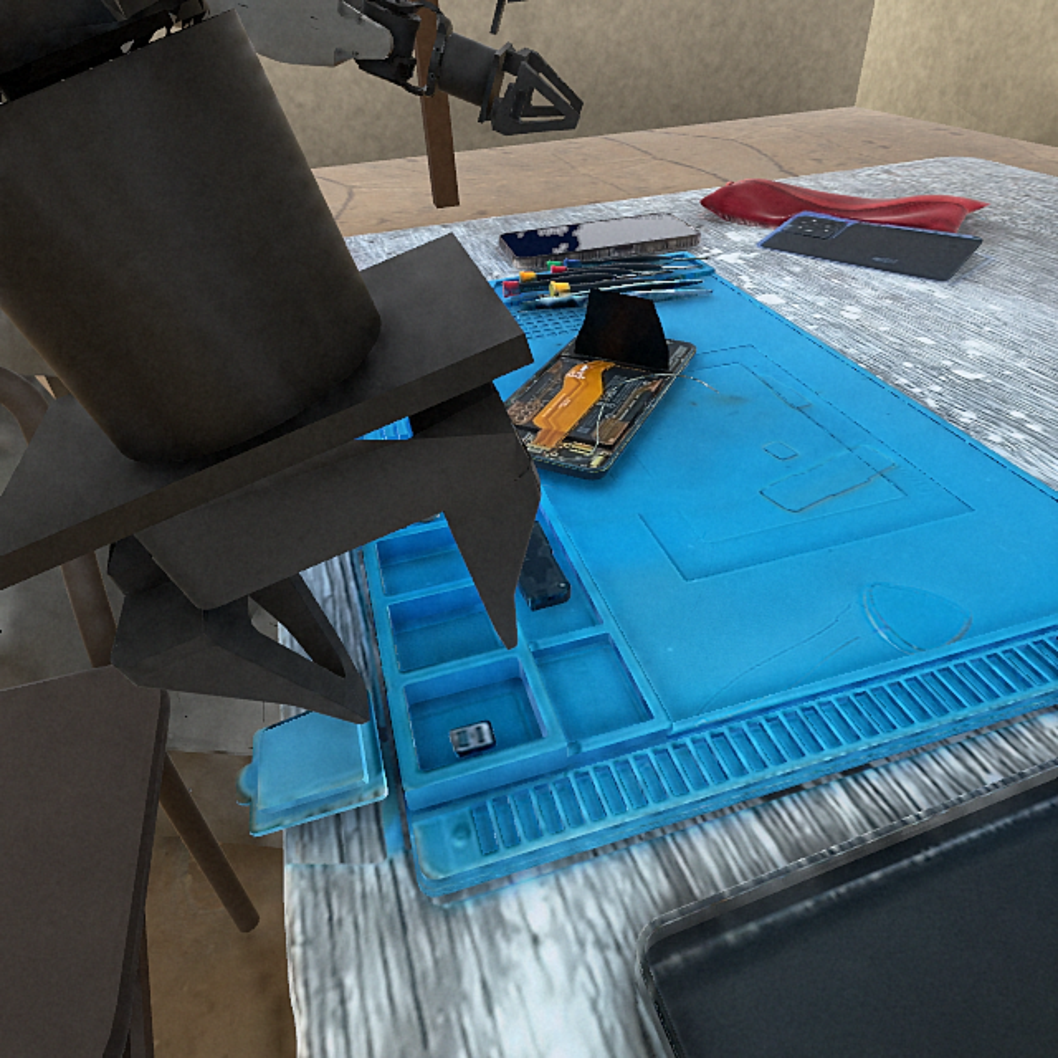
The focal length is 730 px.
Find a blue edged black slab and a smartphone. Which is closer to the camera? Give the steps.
Blue edged black slab: pixel (881, 253), depth ≈ 58.9 cm
Smartphone: pixel (624, 230), depth ≈ 65.9 cm
Compare the depths: 58.9 < 65.9
Closer to the camera: blue edged black slab
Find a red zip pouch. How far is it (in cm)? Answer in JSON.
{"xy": [776, 199], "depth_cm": 70.2}
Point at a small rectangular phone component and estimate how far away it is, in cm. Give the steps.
Location: (480, 733)
Edges: (451, 744), (494, 732)
Size in the image = √((494 − 451)² + (744 − 732)²) = 45 px
True size ≈ 1.4 cm
Depth = focal length × true size ÷ size in the image = 730 × 1.4 ÷ 45 = 22.7 cm
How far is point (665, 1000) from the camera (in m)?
0.178
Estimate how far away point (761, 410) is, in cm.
40.1
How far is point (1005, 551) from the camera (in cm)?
29.7
